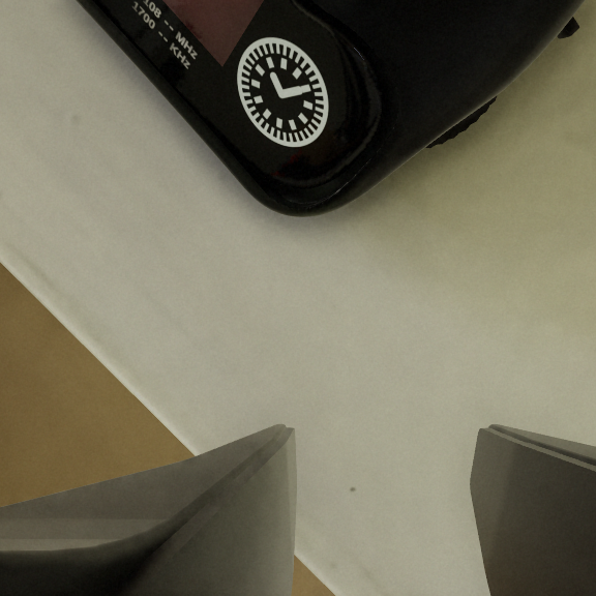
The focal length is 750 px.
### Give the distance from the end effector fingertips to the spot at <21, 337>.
272mm

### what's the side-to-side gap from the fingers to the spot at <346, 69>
5mm to the left

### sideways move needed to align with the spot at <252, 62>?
20mm to the left

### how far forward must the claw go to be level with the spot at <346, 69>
49mm

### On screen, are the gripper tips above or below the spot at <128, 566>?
above

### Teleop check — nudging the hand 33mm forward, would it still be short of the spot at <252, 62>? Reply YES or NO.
YES

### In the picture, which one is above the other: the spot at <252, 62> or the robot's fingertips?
the spot at <252, 62>

